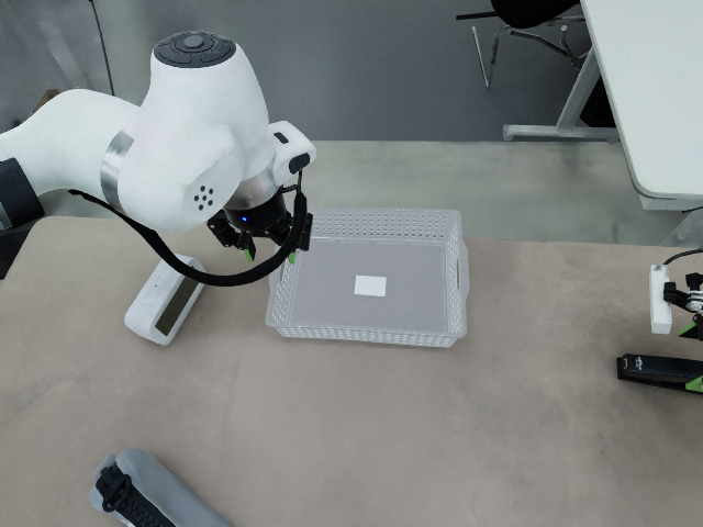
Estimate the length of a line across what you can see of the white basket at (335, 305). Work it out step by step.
Real span ≈ 21.8 cm
Edge pixels: (364, 341), (373, 207)
Apparent span = √((373 − 364)² + (341 − 207)²) = 134 px
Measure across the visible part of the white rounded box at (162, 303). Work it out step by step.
Real span ≈ 8.2 cm
Edge pixels: (141, 290), (185, 318)
Apparent span = √((185 − 141)² + (318 − 290)²) = 52 px
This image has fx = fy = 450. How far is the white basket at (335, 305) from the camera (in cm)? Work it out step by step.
Distance = focal length × real span / apparent span = 450 × 21.8 / 134 = 73.2 cm
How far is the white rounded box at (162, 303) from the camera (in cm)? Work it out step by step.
Distance = focal length × real span / apparent span = 450 × 8.2 / 52 = 71.0 cm
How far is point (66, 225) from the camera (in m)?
0.848
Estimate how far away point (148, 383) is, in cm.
68.6
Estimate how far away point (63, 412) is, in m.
0.671
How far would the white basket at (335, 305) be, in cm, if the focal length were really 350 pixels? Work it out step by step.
Distance = focal length × real span / apparent span = 350 × 21.8 / 134 = 56.9 cm
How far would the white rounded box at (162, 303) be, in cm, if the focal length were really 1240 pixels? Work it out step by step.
Distance = focal length × real span / apparent span = 1240 × 8.2 / 52 = 195.5 cm
